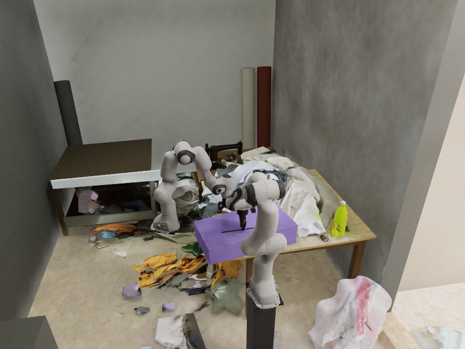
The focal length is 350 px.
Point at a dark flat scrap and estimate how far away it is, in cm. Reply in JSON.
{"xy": [191, 334], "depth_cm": 262.7}
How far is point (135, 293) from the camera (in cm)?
298.7
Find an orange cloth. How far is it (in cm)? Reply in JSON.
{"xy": [190, 264], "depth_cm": 326.1}
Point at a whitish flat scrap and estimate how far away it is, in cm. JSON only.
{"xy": [169, 329], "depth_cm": 269.7}
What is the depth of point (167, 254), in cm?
344.4
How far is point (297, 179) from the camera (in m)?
2.917
